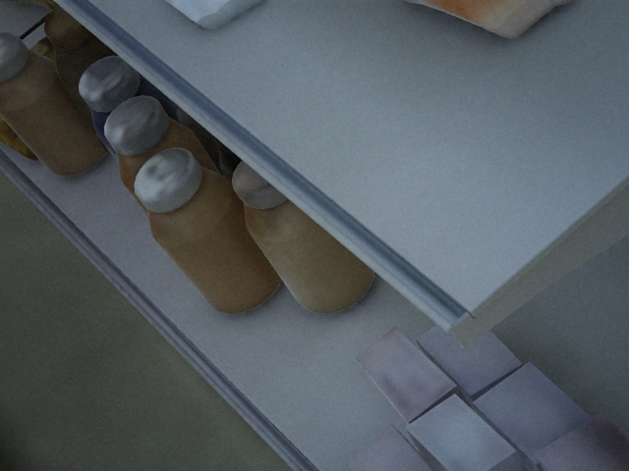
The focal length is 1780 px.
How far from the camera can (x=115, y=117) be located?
1212 mm

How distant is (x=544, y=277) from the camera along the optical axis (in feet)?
2.27

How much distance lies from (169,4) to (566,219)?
28.1cm

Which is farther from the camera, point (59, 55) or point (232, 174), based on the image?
point (59, 55)

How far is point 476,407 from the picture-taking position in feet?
3.38

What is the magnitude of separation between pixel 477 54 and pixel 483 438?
1.010 ft

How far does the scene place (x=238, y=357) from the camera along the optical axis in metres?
1.20

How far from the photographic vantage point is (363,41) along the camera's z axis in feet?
2.63

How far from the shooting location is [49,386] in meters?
1.39

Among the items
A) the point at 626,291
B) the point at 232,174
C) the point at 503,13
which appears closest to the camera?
the point at 503,13

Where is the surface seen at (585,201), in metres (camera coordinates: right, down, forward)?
(0.104, -0.013, 0.687)

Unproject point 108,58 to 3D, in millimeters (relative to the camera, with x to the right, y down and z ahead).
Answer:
(-146, -126, 1264)

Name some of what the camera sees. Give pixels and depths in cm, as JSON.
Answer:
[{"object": "small drink bottle", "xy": [22, 81], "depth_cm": 132.9}]

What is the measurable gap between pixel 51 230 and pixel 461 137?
82.9 centimetres

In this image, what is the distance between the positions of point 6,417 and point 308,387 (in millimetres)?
332

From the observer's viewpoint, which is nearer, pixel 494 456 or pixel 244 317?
pixel 494 456

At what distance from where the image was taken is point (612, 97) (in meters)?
0.72

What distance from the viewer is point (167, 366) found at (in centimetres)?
135.4
